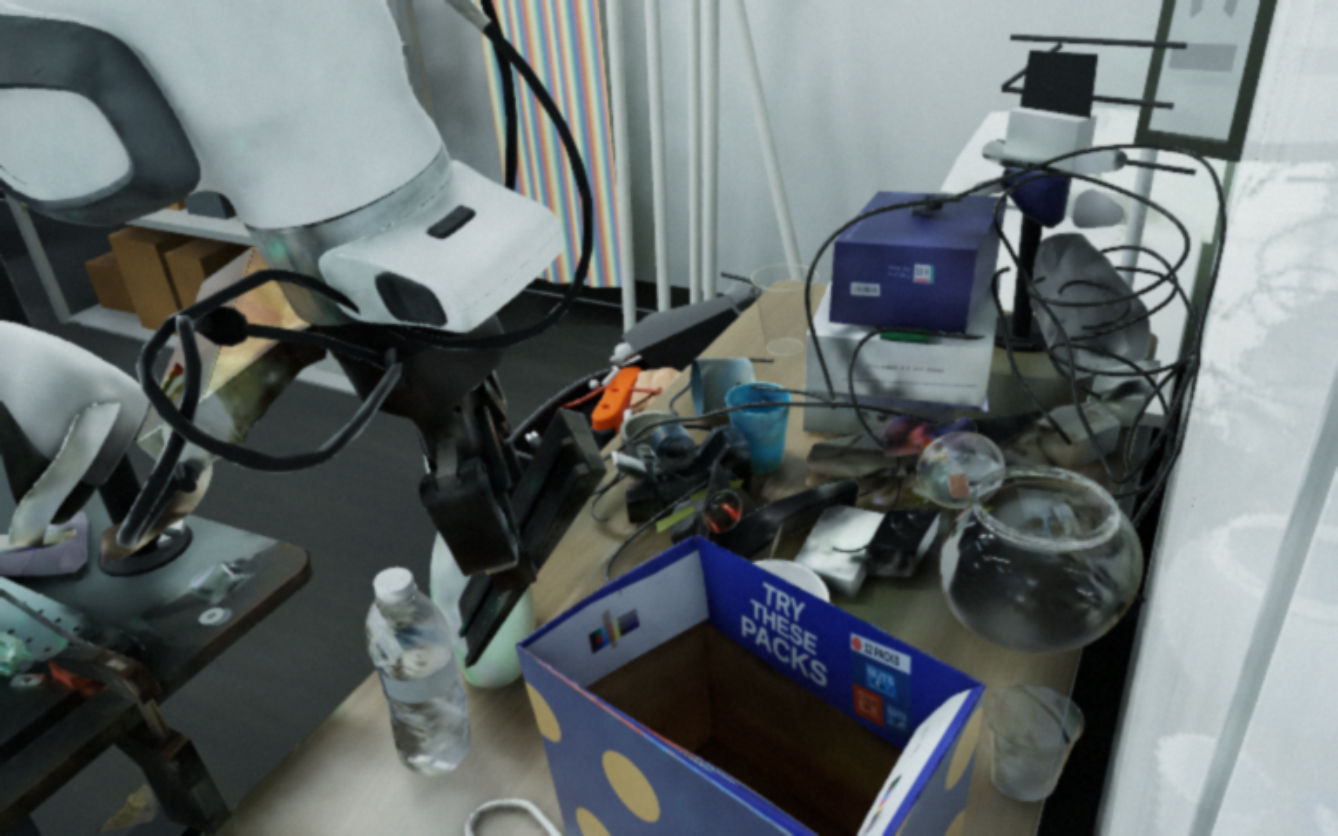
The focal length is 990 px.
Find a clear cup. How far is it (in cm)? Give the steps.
Location: (1030, 734)
Edges: (1033, 684), (1033, 800)
Size in the image = 800 − 684 = 116 px
Real size ≈ 9.0 cm
Depth = focal length × real size / size in the image = 990 × 9.0 / 116 = 76.8 cm
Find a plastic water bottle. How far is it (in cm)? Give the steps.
Location: (439, 694)
Edges: (383, 693), (461, 673)
Size in the image = √((461 − 383)² + (693 − 673)²) = 81 px
Real size ≈ 6.4 cm
Depth = focal length × real size / size in the image = 990 × 6.4 / 81 = 78.2 cm
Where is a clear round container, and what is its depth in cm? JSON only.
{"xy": [1079, 587], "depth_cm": 84.6}
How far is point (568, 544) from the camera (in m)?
1.110
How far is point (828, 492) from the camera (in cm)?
109.5
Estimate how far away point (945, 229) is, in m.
1.164
